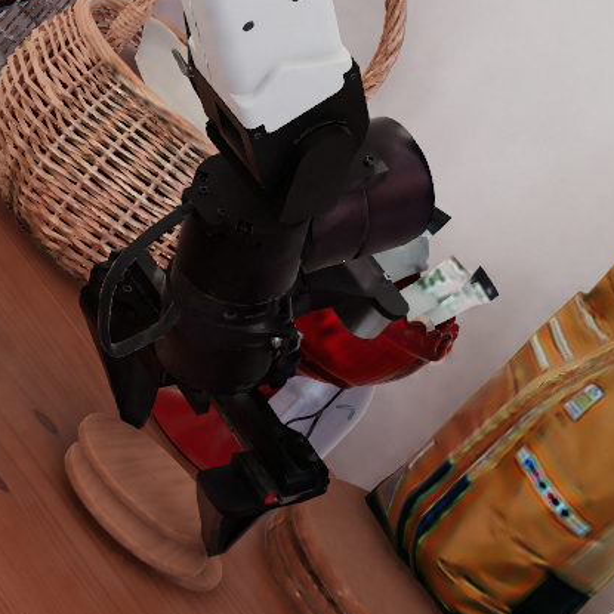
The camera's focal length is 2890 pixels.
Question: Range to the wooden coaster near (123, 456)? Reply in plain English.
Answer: Around 1.43m.

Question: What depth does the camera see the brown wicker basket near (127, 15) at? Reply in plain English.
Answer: The brown wicker basket near (127, 15) sits about 1.60m away.

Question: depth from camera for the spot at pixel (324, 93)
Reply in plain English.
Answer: I'd say 1.25m.

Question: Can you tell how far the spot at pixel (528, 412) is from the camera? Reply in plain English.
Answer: 1.53m, roughly.

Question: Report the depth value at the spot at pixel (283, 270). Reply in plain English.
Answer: The depth is 1.33m.

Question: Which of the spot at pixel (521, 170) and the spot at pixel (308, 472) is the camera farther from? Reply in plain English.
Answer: the spot at pixel (521, 170)

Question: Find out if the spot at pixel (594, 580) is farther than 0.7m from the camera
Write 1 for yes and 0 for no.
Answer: 1

